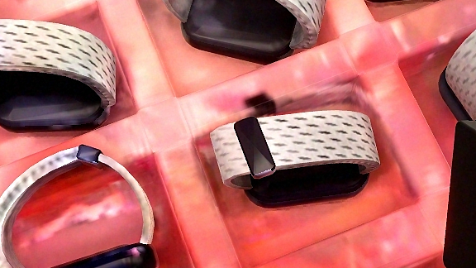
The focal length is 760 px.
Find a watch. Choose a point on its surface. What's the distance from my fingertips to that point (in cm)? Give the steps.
Where the fingertips would meet: at (175, 159), depth ≈ 11.3 cm
Watch: at (319, 170), depth ≈ 31.3 cm
Forward = object depth - fingertip depth = 31.3 - 11.3 = 20.0 cm
Right of the fingertips ≈ 6.4 cm
Down from the fingertips ≈ 2.8 cm
Distance = √(forward² + right² + down²) = √(20.0² + 6.4² + 2.8²) = 21.2 cm
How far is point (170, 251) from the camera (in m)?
0.315
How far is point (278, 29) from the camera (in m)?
0.335
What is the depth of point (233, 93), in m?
0.313
